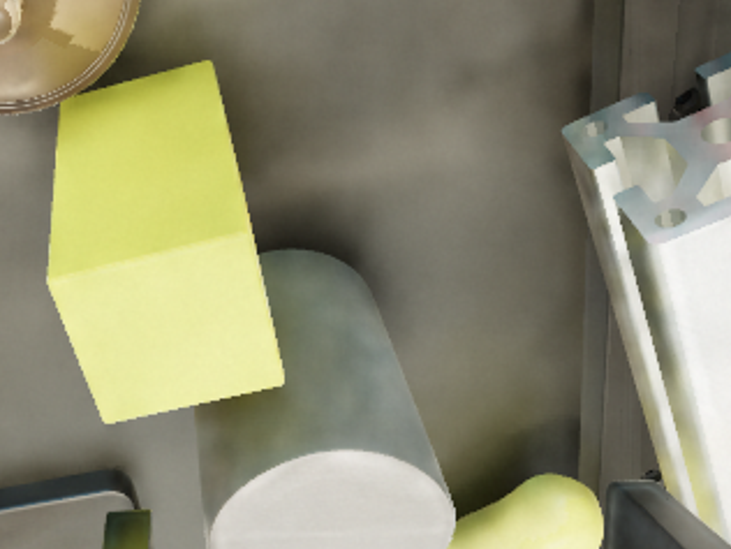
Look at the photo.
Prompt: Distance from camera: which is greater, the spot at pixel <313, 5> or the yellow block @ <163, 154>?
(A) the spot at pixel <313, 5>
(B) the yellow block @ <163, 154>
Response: A

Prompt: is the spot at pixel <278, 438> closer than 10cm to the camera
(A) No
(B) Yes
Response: A

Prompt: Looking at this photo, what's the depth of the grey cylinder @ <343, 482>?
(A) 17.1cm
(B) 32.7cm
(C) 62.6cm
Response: A

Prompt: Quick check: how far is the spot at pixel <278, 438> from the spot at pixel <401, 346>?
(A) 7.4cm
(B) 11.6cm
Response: A

